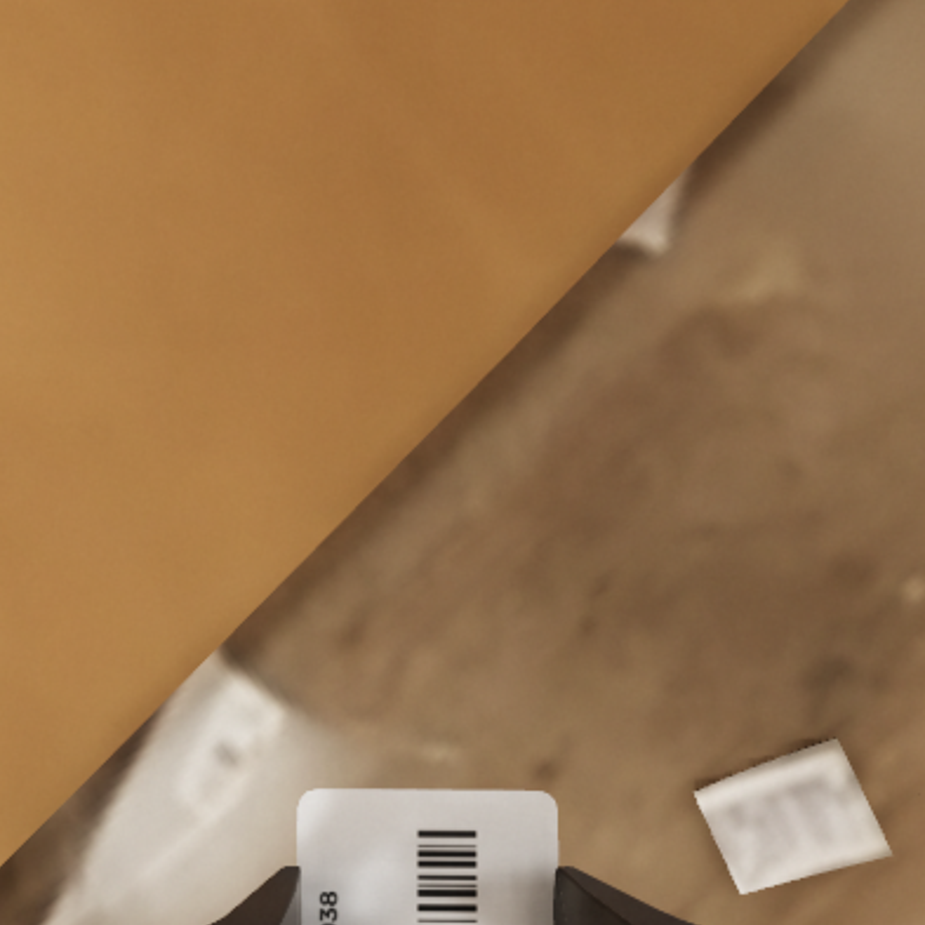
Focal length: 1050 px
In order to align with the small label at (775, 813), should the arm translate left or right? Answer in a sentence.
The lateral correction needed for the small label at (775, 813) is to the right.
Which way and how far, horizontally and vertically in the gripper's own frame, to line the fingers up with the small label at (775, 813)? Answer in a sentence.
The sideways and vertical offset from the gripper's axis to the small label at (775, 813) is 10.0 centimetres to the right and 4.3 centimetres down.
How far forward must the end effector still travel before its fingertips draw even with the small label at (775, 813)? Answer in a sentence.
Counting only the direction the gripper points, the small label at (775, 813) is ahead of the jaw tips by 10.6 centimetres.
